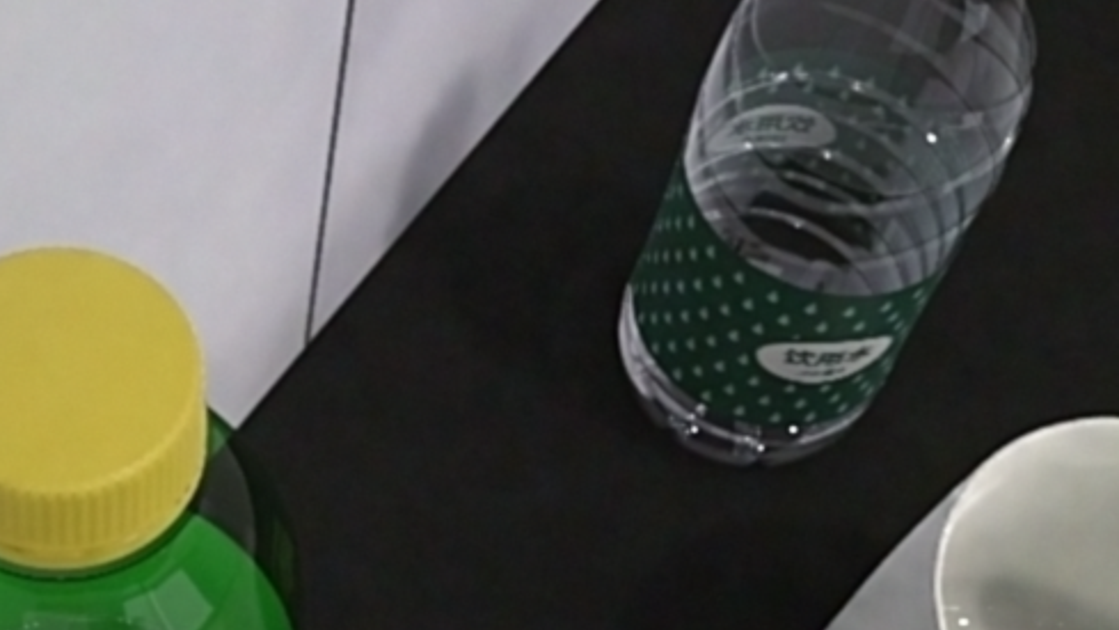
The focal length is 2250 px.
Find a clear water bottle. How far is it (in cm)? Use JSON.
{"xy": [873, 60], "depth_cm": 39.4}
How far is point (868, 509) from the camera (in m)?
0.51
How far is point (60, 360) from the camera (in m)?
0.23
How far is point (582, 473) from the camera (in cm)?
51.0
